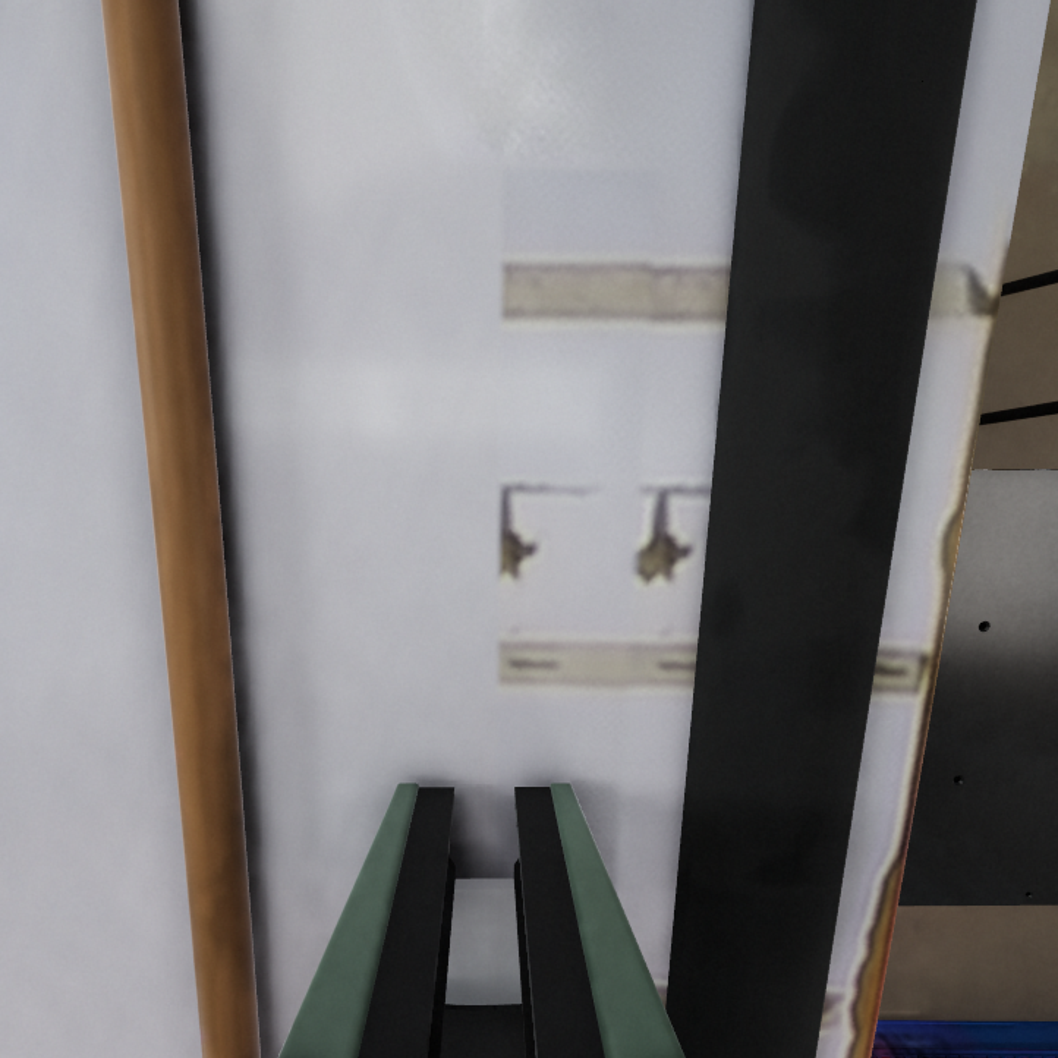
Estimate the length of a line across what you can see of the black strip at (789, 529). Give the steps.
Actual size ≈ 3.6 cm
Opposite edges: (709, 518), (893, 545)
Apparent size = √((893 − 709)² + (545 − 518)²) = 186 px
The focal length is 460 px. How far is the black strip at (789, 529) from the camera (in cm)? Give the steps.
Distance = focal length × actual size / apparent size = 460 × 3.6 / 186 = 8.9 cm
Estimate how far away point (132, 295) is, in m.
0.076
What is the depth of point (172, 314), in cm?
7.6
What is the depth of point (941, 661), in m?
0.515
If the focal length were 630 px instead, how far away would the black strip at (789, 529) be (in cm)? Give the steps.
Distance = focal length × actual size / apparent size = 630 × 3.6 / 186 = 12.2 cm
